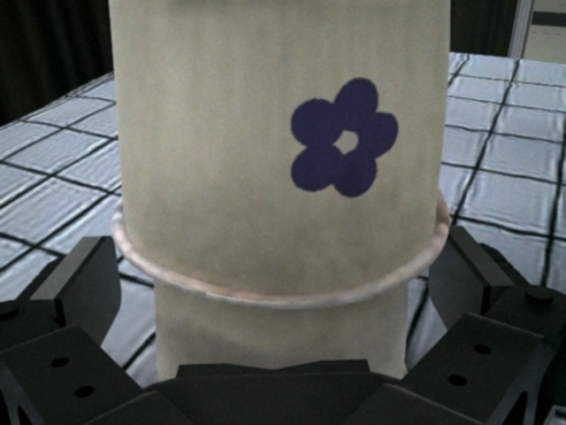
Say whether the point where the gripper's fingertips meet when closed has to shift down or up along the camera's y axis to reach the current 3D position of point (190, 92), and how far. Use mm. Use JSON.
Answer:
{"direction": "up", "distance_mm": 30}

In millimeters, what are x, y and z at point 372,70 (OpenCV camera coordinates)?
(13, -21, 80)

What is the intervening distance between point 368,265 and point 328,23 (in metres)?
0.042

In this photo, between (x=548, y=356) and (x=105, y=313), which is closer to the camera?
(x=548, y=356)

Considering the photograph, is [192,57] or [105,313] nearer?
[192,57]

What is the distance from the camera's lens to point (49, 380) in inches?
2.96

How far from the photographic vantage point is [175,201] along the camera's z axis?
90mm

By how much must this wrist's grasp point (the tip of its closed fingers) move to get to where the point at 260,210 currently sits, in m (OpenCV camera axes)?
(-0.001, -0.012, -0.069)

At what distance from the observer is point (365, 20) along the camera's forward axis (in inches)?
3.00

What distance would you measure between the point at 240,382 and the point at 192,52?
0.163 ft

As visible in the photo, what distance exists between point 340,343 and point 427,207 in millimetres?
33

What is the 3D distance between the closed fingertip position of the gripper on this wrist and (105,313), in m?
0.048

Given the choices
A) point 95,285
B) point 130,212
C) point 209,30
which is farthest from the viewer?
point 95,285

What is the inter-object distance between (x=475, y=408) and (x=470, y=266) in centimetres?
5.6

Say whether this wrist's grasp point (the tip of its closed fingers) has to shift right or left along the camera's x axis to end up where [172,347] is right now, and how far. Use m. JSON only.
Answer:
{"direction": "left", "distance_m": 0.022}

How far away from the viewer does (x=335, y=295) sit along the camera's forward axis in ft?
0.306

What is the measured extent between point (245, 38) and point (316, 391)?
0.052m

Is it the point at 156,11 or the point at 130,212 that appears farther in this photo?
the point at 130,212

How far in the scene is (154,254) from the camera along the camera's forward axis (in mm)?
102

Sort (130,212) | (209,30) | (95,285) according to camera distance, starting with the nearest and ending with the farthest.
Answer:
(209,30)
(130,212)
(95,285)

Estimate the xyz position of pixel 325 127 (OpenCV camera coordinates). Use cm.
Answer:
(0.6, -1.3, 8.1)

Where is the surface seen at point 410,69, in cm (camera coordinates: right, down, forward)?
(2.0, -2.2, 8.4)

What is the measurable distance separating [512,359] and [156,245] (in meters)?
0.062

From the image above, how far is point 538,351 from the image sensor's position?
0.268 ft

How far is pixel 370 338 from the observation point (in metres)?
0.114

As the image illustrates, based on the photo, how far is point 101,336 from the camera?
13.3 centimetres

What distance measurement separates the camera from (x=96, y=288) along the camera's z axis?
13.1 centimetres
